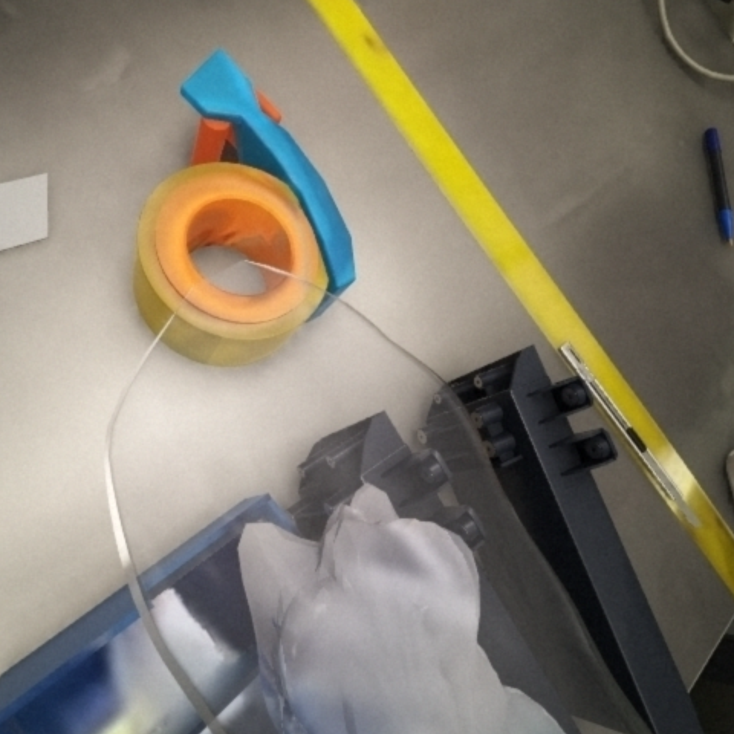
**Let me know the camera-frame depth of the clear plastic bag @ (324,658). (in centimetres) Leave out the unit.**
13.0

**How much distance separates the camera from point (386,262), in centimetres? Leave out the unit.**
38.2

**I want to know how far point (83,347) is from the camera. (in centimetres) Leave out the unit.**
28.1

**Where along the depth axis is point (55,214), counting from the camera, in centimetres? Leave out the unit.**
29.3

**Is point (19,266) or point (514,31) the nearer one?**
point (19,266)

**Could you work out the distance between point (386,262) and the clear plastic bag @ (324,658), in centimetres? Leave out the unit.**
29.1

